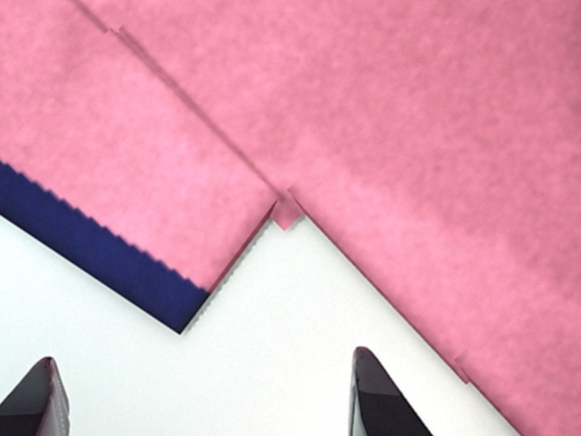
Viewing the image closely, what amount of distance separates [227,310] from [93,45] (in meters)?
0.09

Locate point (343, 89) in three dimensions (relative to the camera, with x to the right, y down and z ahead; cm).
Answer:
(1.5, -3.6, 25.3)

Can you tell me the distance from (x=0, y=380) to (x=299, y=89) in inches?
5.01

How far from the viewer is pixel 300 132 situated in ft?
0.84

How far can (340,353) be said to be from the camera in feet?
0.87

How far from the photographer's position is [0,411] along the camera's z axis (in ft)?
0.32

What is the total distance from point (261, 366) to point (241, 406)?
1.4 centimetres

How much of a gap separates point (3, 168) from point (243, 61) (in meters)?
0.08

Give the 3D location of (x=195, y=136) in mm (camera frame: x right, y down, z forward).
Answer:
(-27, -23, 260)

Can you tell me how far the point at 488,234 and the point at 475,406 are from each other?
50mm

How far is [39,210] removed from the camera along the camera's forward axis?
26.8cm

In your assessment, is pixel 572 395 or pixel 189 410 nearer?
pixel 572 395

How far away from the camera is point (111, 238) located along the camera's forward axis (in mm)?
266

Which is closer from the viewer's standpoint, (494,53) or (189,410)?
(494,53)

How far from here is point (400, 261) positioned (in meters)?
0.26

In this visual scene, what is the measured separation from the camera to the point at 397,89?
0.25 metres

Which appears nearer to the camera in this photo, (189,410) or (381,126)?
(381,126)

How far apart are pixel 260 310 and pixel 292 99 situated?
0.06m

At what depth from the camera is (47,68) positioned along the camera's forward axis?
0.867ft

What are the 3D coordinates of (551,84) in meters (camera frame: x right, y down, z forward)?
(0.071, -0.036, 0.245)

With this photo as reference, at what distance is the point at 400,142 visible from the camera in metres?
0.25
